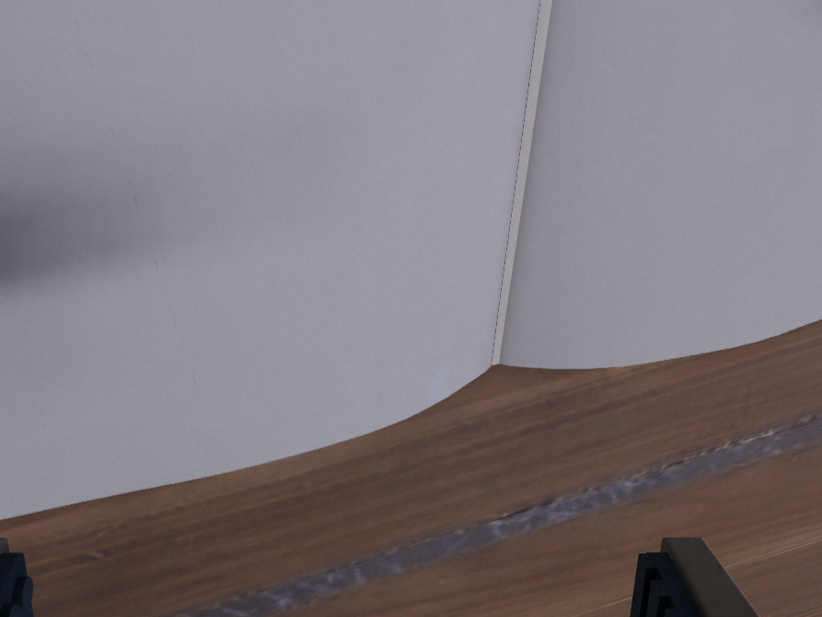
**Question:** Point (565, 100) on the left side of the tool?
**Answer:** No.

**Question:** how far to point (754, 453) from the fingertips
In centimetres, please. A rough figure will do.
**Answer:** 38 centimetres.

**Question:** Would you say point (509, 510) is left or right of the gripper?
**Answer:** Right.

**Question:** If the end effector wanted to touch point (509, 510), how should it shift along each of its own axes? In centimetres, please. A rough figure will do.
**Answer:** 7 centimetres right; 17 centimetres down; 25 centimetres forward.

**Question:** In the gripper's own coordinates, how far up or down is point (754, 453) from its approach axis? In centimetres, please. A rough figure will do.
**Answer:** 16 centimetres down.

